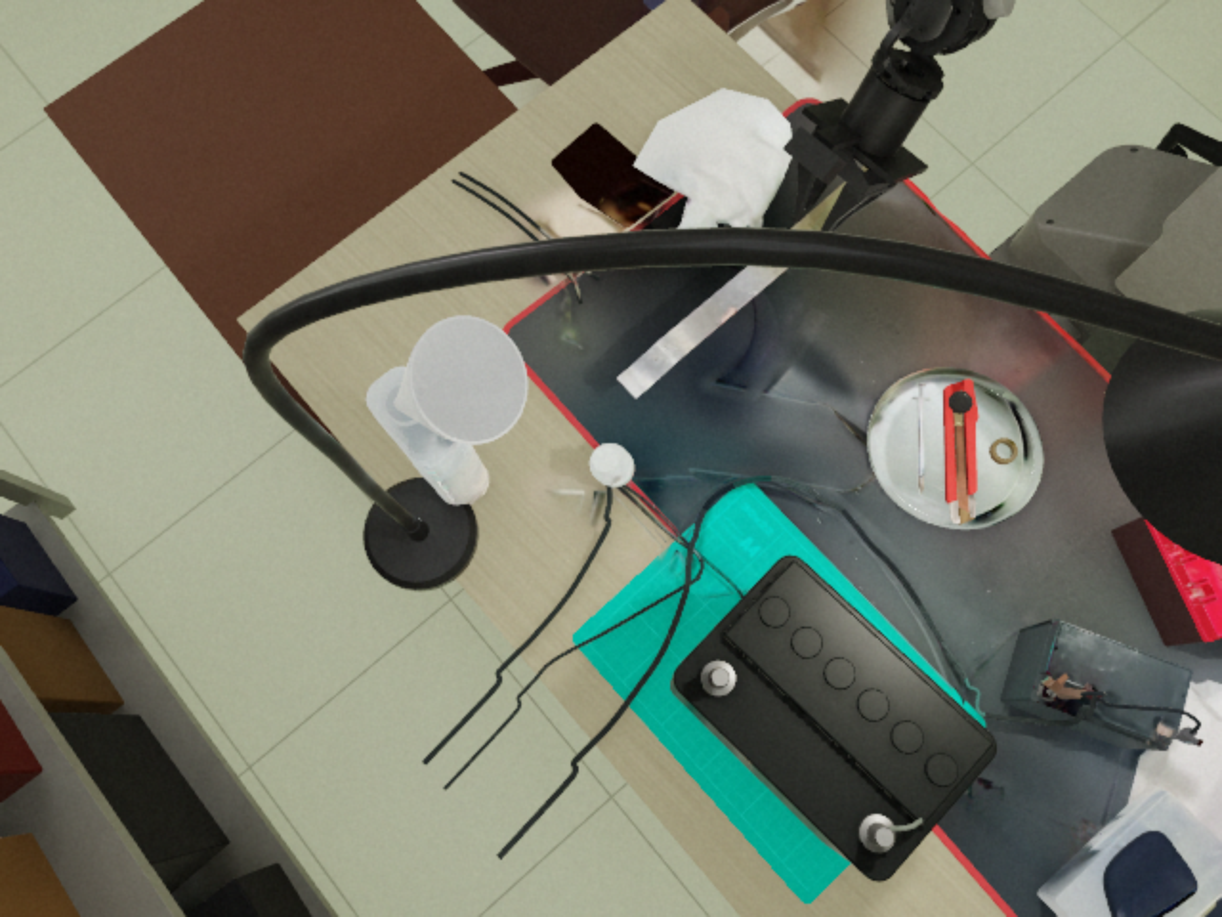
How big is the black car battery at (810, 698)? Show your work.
True size ≈ 19.3 cm
Opposite edges: (723, 618), (941, 819)
Size in pixels = √((941 − 723)² + (819 − 618)²) = 297 px
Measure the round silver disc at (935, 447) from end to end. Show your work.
True size ≈ 15.7 cm
Opposite edges: (869, 447), (1042, 447)
Size in pixels = 1042 − 869 = 173 px
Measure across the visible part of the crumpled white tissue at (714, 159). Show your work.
True size ≈ 14.2 cm
Opposite edges: (651, 132), (778, 188)
Size in pixels = √((778 − 651)² + (188 − 132)²) = 139 px
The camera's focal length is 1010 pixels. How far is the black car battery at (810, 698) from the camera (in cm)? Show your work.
Distance = focal length × true size / size in pixels = 1010 × 19.3 / 297 = 65.6 cm
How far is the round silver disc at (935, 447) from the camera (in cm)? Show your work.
Distance = focal length × true size / size in pixels = 1010 × 15.7 / 173 = 91.7 cm
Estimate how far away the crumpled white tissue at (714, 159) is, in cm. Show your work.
Distance = focal length × true size / size in pixels = 1010 × 14.2 / 139 = 103.2 cm
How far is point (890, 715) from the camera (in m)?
0.687
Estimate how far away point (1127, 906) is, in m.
0.777
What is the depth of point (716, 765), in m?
0.873
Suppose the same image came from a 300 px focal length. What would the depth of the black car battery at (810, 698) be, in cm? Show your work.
Distance = focal length × true size / size in pixels = 300 × 19.3 / 297 = 19.5 cm
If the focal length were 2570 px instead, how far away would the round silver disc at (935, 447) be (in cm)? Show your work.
Distance = focal length × true size / size in pixels = 2570 × 15.7 / 173 = 233.2 cm
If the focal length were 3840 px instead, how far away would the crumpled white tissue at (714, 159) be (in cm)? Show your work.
Distance = focal length × true size / size in pixels = 3840 × 14.2 / 139 = 392.3 cm
